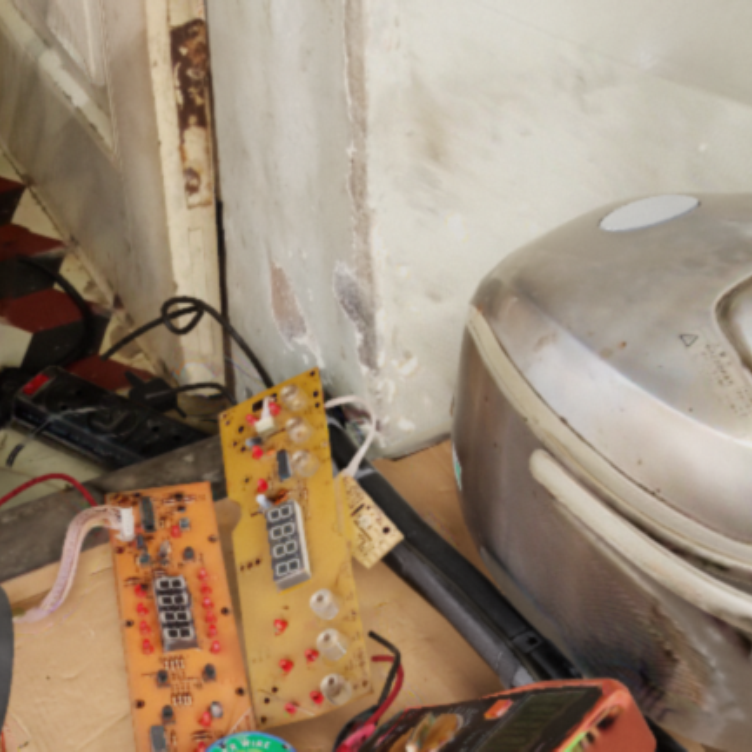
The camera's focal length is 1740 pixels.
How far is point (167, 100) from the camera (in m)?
1.198
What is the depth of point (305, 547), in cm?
99.4
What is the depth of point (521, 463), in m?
0.914
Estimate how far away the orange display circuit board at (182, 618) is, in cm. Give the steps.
True span ≈ 6.5 cm
Opposite edges: (120, 627), (233, 612)
Span in pixels = √((233 − 120)² + (627 − 612)²) = 114 px
Distance from the camera = focal length × true span / span in pixels = 1740 × 6.5 / 114 = 99.2 cm
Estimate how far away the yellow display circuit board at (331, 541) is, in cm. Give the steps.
True span ≈ 9.9 cm
Opposite edges: (235, 554), (401, 533)
Span in pixels = √((401 − 235)² + (554 − 533)²) = 167 px
Distance from the camera = focal length × true span / span in pixels = 1740 × 9.9 / 167 = 103.1 cm
